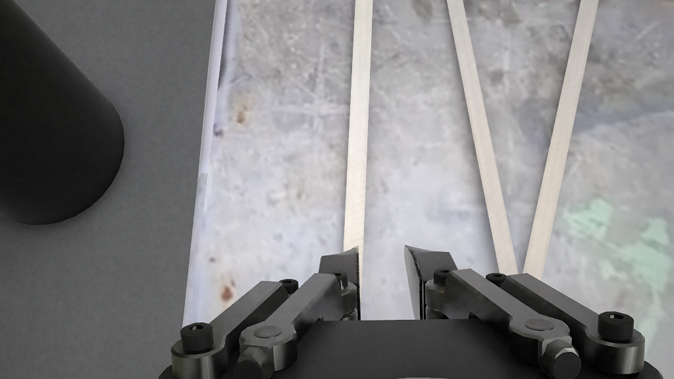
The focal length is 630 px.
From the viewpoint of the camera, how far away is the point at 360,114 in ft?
0.90

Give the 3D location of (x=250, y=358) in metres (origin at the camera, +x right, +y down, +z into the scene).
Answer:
(-0.016, 0.031, 0.114)

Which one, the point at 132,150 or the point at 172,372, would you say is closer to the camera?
the point at 172,372

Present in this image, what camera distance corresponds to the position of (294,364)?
122mm

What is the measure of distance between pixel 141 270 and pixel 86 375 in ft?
0.28

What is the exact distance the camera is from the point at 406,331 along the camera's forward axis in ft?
0.45

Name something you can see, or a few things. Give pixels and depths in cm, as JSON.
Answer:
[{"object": "off-white strip", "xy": [468, 62], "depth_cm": 27.8}]

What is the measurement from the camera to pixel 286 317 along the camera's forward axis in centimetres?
12.9

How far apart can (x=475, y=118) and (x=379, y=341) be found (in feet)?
0.52

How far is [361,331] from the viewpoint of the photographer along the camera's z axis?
13.6 cm

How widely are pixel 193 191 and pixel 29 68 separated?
16.7 cm

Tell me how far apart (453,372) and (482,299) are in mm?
24

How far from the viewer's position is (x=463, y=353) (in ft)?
0.41

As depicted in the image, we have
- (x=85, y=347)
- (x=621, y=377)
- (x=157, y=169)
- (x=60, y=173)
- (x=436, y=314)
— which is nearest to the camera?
(x=621, y=377)

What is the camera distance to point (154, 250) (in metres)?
0.50

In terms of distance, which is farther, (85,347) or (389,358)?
(85,347)

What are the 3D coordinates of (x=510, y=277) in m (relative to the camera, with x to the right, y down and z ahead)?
(0.040, 0.020, 0.148)

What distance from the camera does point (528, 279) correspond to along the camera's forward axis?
5.72 inches
